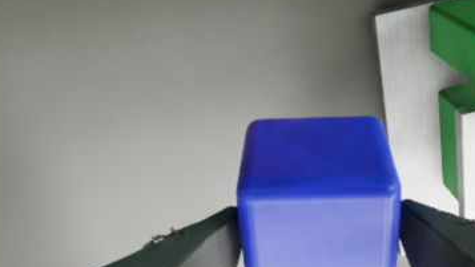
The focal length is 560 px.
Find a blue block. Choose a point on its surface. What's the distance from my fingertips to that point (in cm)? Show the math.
Where the fingertips would meet: at (317, 213), depth ≈ 16.3 cm
Blue block: at (305, 237), depth ≈ 14.1 cm
Ahead = object depth − fingertip depth = 14.1 − 16.3 = -2.2 cm
Right of the fingertips ≈ -0.4 cm
Down from the fingertips ≈ 0.4 cm
Distance = √(ahead² + right² + down²) = √((-2.2)² + (-0.4)² + 0.4²) = 2.3 cm
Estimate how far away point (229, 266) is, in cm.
14.8
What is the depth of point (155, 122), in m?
0.324
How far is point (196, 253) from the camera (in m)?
0.121
